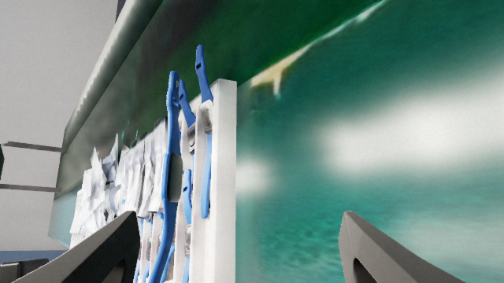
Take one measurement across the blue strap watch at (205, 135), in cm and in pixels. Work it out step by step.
Physical size ≈ 22.7 cm
Edge pixels: (203, 45), (208, 202)
Apparent size = √((208 − 203)² + (202 − 45)²) = 157 px
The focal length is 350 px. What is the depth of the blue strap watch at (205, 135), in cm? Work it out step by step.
Depth = focal length × physical size ÷ apparent size = 350 × 22.7 ÷ 157 = 50.6 cm
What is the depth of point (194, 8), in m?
0.712
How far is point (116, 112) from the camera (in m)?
1.259
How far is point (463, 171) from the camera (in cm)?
21.9
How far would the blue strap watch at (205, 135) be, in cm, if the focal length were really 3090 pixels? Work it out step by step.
Depth = focal length × physical size ÷ apparent size = 3090 × 22.7 ÷ 157 = 446.8 cm
